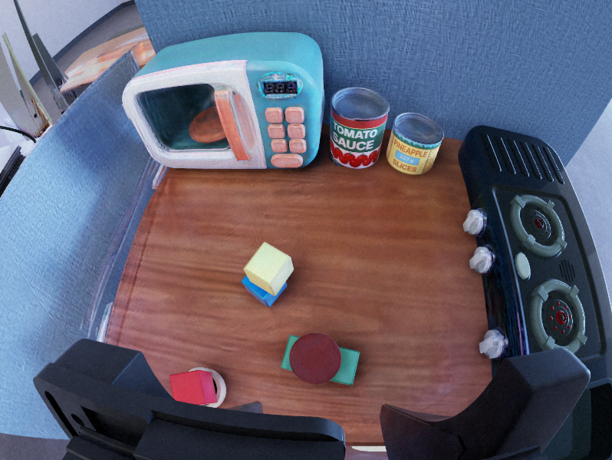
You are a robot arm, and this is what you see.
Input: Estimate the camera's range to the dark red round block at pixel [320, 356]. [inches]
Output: ~8.7 inches
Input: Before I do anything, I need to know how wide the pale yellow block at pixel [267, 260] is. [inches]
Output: ~1.5 inches
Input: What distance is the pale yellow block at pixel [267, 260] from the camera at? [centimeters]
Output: ~24.4 centimeters
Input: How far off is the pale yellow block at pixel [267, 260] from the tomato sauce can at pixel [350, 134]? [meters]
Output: ~0.174 meters
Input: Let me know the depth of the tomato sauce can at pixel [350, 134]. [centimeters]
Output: ~32.3 centimeters
